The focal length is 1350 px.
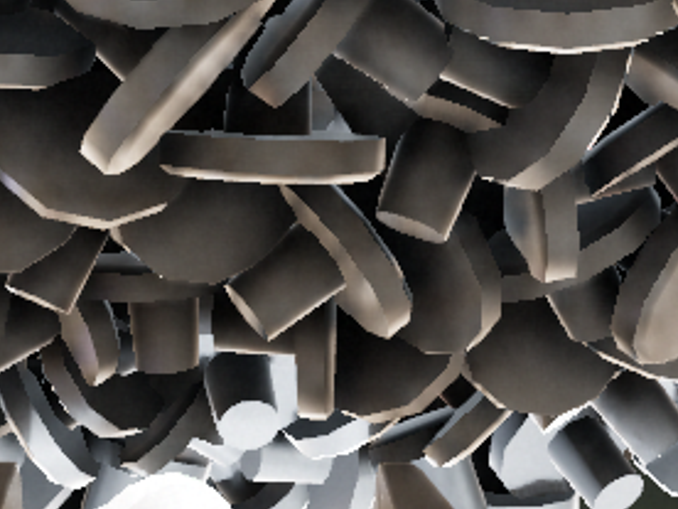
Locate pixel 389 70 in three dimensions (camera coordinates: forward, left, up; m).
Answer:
(0.082, -0.003, 0.011)

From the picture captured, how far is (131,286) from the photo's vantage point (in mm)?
99

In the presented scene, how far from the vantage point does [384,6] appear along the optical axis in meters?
0.081

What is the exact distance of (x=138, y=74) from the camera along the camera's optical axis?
0.075m

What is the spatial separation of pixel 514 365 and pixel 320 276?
21mm

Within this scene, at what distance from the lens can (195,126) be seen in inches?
3.46

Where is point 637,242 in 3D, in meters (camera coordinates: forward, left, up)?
(0.097, -0.021, 0.001)

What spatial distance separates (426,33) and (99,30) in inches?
0.78

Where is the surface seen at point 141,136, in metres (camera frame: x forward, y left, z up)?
(0.077, 0.011, 0.007)

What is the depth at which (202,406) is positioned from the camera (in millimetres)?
118

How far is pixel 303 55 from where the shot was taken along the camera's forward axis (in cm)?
7.7

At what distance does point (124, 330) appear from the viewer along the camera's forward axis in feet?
0.364

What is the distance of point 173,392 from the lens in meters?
0.119

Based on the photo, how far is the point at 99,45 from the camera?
0.080 metres
